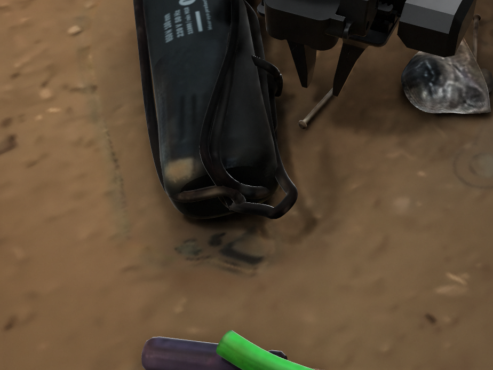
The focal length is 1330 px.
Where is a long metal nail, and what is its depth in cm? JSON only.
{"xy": [330, 94], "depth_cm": 97.4}
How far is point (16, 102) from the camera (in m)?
1.010
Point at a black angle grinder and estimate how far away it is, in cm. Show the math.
Location: (229, 78)
Edge pixels: (143, 97), (282, 79)
Span in pixels = √((282 − 143)² + (97 − 79)²) = 140 px
True span ≈ 10.1 cm
Depth = focal length × true span / span in pixels = 1330 × 10.1 / 140 = 96.0 cm
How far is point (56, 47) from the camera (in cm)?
104.7
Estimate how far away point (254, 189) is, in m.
0.874
